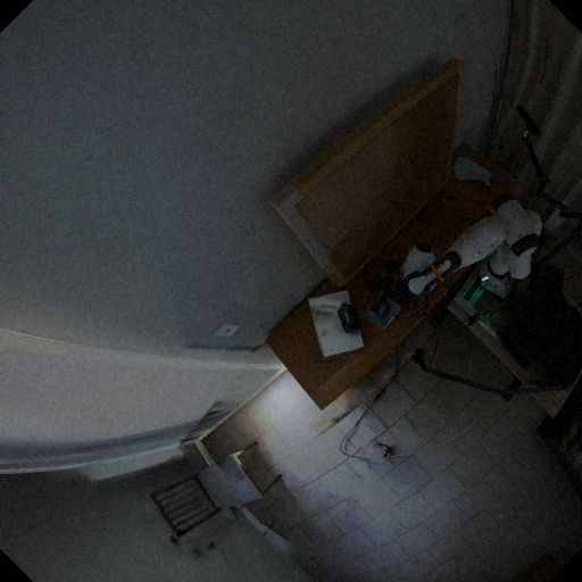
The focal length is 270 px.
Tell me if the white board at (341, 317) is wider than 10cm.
yes

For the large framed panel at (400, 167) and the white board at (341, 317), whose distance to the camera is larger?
white board

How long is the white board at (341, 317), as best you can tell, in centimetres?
31

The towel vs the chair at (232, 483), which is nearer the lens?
towel

